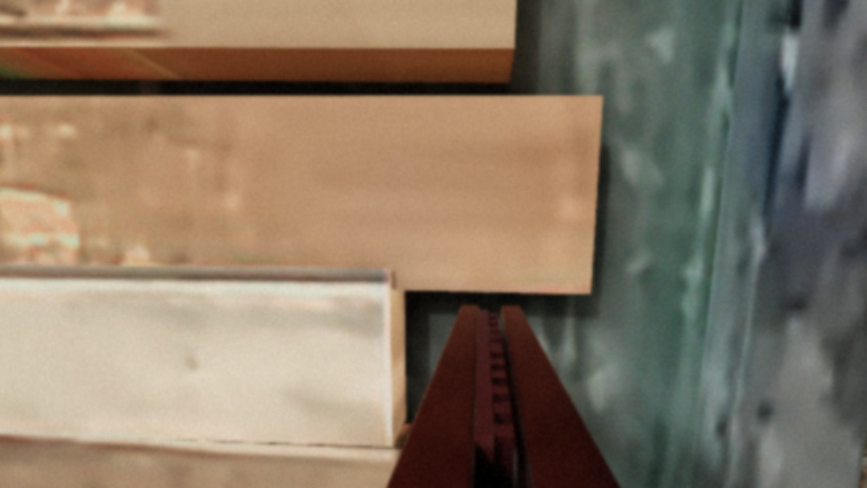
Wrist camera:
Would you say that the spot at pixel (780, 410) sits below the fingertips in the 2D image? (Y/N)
Y.
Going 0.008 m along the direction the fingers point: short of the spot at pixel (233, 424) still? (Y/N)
Y
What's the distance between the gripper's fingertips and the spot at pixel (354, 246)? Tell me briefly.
Estimated at 0.052 m.
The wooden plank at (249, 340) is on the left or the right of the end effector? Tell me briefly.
My answer: left.
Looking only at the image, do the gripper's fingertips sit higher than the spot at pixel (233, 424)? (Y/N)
Y.
